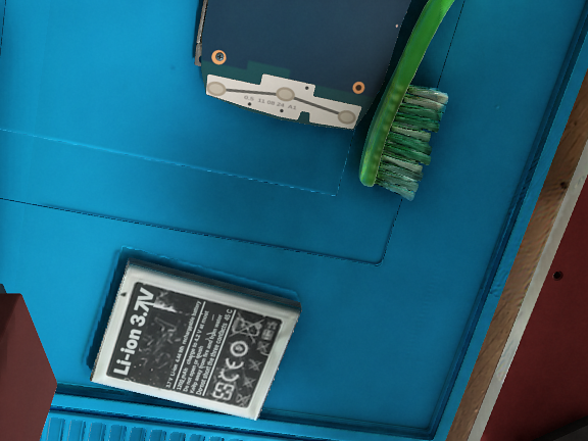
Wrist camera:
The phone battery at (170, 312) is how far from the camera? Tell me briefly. 213 millimeters from the camera.
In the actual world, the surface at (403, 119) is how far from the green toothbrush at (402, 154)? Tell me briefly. About 10 millimeters.
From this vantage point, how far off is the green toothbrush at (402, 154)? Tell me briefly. Estimated at 196 millimeters.
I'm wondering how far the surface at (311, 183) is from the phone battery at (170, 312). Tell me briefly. ~59 millimeters
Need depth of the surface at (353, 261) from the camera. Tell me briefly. 219 millimeters, roughly.
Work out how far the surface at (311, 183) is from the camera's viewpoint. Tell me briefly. 208 millimeters, roughly.
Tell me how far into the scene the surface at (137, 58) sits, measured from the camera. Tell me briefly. Roughly 190 millimeters from the viewpoint.
